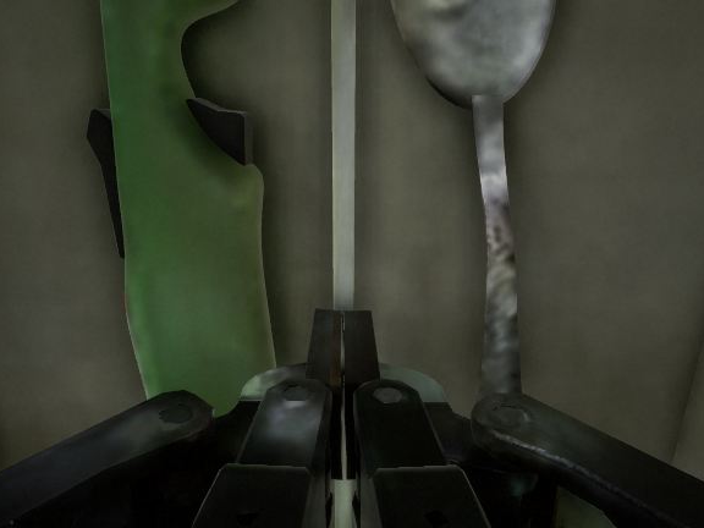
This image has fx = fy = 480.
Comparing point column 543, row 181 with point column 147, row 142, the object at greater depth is point column 543, row 181.
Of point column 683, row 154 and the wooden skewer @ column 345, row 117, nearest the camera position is the wooden skewer @ column 345, row 117.
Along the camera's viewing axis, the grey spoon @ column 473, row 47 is 0.124 m out.
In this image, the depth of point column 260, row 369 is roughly 0.135 m.
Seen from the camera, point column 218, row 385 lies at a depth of 0.135 m.
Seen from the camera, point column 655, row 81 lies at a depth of 0.128 m.
